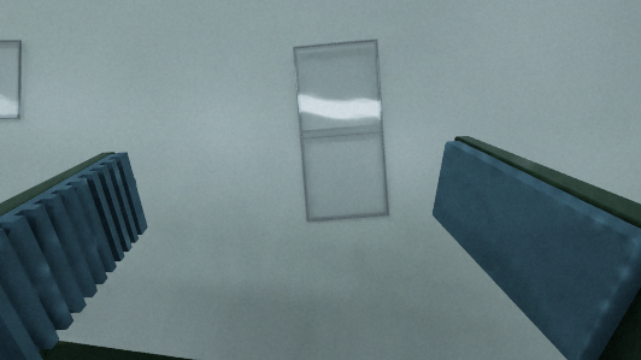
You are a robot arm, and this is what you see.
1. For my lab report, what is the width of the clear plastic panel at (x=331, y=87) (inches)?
Roughly 2.0 in
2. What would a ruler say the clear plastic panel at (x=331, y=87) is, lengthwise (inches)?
Roughly 4.2 in
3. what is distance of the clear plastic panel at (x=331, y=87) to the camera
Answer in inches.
Roughly 6.9 in
